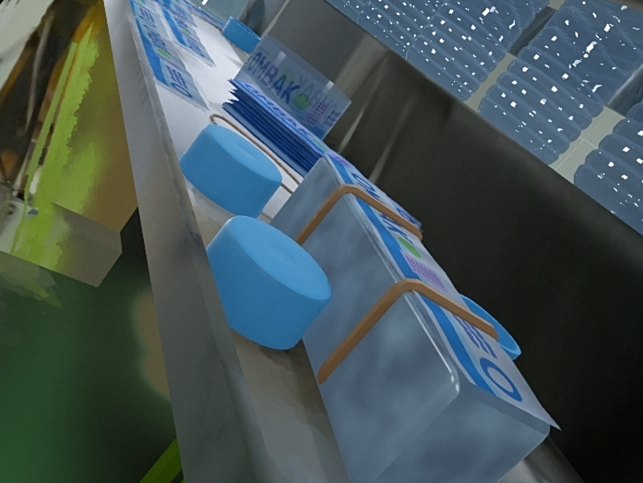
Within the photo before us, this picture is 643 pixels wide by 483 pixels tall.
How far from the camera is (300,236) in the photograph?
18.7 cm

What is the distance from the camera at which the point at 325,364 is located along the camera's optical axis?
147 mm

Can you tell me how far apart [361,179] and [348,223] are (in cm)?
4.5

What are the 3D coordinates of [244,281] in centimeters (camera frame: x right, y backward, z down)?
(-1.8, -14.3, 0.9)

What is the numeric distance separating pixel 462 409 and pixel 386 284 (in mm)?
37

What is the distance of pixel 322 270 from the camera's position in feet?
0.563

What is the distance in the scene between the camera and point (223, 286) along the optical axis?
14.5 centimetres

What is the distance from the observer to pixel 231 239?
0.146m

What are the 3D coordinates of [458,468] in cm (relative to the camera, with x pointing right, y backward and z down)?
(2.7, -12.6, 4.6)

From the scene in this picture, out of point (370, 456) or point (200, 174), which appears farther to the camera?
point (200, 174)

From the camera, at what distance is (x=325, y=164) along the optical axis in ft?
0.659

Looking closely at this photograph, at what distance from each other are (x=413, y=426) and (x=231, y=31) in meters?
0.497

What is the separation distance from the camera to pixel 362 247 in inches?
6.34

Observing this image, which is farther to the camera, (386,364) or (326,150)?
(326,150)

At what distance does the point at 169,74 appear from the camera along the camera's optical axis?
0.993 ft

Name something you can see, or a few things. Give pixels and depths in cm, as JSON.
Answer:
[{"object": "loose blue cap", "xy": [277, 283], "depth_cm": 14.2}, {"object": "banded strip pack", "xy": [384, 395], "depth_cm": 12.9}]

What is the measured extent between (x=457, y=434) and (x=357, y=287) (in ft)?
0.150

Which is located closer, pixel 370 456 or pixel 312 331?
pixel 370 456
